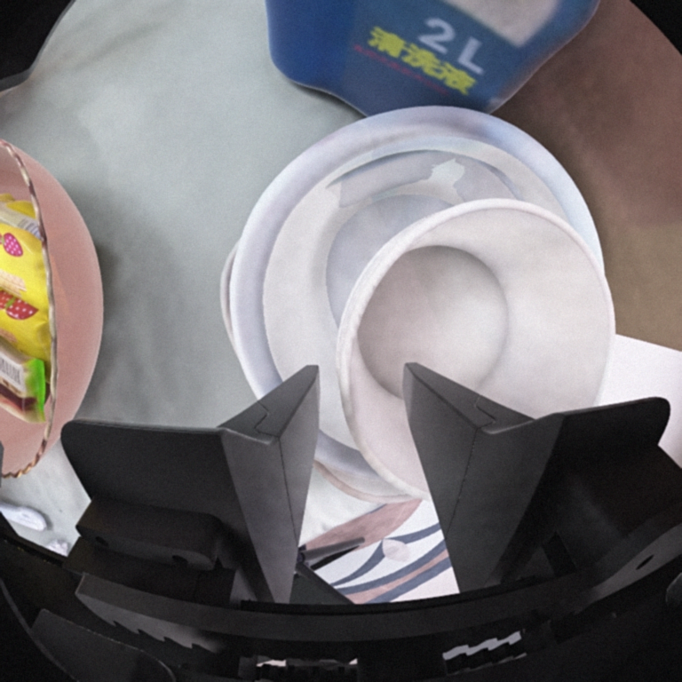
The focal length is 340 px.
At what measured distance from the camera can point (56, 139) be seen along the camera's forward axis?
164 millimetres

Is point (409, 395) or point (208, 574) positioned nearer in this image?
point (208, 574)

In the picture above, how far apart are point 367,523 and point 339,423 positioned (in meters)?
0.806

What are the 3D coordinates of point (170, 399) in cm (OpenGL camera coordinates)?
(-11.6, -4.0, -21.0)

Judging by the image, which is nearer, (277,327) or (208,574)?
(208,574)

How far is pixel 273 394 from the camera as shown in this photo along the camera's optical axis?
0.081 meters

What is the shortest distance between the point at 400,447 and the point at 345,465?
3.5cm

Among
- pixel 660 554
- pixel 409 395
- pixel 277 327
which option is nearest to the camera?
pixel 660 554

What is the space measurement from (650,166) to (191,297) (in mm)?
256

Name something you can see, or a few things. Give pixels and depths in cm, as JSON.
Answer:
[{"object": "white basin", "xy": [392, 173], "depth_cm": 15.9}]

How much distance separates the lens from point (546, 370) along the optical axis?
149mm

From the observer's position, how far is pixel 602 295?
10.7cm

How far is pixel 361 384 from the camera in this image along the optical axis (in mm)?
145

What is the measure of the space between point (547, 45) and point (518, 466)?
12.7 cm

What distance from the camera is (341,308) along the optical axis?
0.669 feet

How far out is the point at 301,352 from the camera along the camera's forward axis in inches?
6.75

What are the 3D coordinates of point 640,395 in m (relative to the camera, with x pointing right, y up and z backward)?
(1.077, -0.196, -0.879)

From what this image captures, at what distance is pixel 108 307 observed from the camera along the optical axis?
0.195 meters
